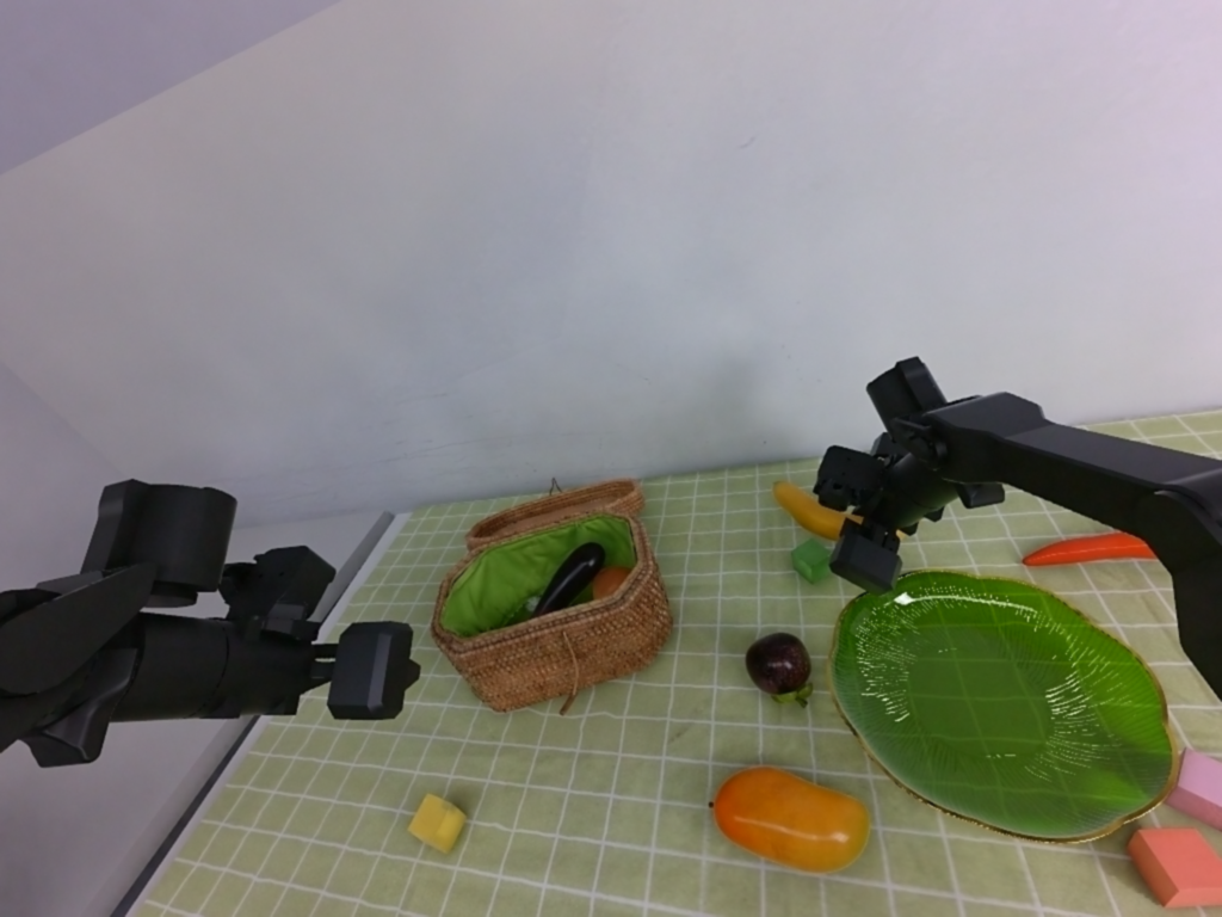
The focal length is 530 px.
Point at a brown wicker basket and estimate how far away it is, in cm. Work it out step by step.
Position in the image: (494, 669)
Endpoints: (449, 660), (650, 544)
Span in pixels = sqrt((650 - 449)^2 + (660 - 544)^2) = 232 px
Actual span ≈ 25.2 cm
Distance from the camera = focal length * actual span / span in pixels = 530 * 25.2 / 232 = 57.6 cm
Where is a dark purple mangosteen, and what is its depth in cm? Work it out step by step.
Position in the image: (783, 657)
Endpoints: (778, 631), (778, 703)
Span in pixels = 703 - 631 = 72 px
Actual span ≈ 6.9 cm
Distance from the camera = focal length * actual span / span in pixels = 530 * 6.9 / 72 = 50.8 cm
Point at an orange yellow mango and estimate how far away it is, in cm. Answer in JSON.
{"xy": [778, 824], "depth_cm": 41.1}
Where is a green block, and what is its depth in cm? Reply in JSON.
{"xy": [810, 551], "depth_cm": 63.6}
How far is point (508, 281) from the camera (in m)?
0.738
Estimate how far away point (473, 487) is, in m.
1.006
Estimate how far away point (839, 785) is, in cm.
46.8
